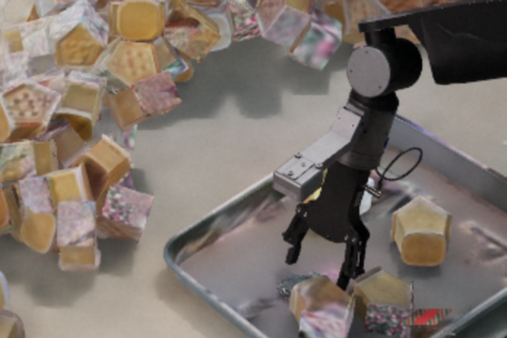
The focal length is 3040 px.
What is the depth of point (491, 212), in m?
3.674
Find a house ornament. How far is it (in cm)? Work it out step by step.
Position in the image: (379, 306)
Opposite edges: (352, 281), (418, 327)
Apparent size = √((418 - 352)² + (327 - 281)²) = 80 px
Actual size ≈ 9.5 cm
Distance = focal length × actual size / apparent size = 3040 × 9.5 / 80 = 361.0 cm
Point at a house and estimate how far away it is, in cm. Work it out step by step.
Position in the image: (310, 299)
Opposite edges: (289, 300), (353, 318)
Apparent size = √((353 - 289)² + (318 - 300)²) = 66 px
Actual size ≈ 7.9 cm
Distance = focal length × actual size / apparent size = 3040 × 7.9 / 66 = 363.9 cm
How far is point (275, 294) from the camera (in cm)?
354.5
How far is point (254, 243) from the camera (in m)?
3.616
